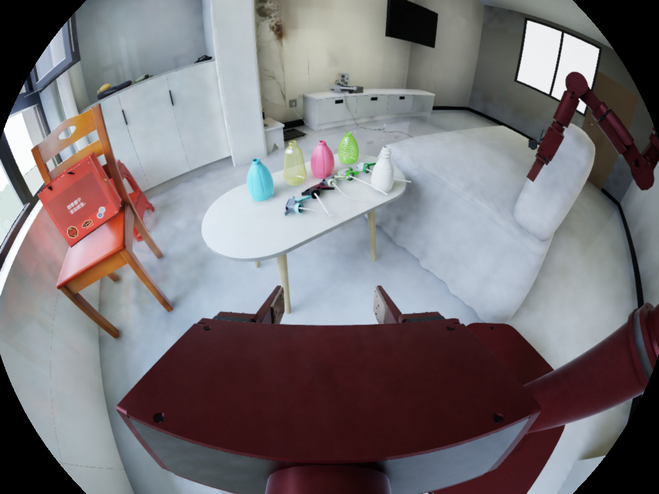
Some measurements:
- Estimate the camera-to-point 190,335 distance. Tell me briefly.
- 10 centimeters or so.
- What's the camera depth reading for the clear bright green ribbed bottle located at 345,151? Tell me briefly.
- 90 centimeters or so.
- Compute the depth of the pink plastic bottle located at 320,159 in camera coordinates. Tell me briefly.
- Close to 81 centimeters.
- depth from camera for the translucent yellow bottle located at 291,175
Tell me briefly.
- Roughly 79 centimeters from the viewpoint.
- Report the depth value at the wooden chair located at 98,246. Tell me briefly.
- Somewhere near 60 centimeters.
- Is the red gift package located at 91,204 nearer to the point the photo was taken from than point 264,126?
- Yes
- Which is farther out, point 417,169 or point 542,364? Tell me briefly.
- Point 417,169 is the farther one.
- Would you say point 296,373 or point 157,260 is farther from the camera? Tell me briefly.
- Point 157,260 lies farther out.
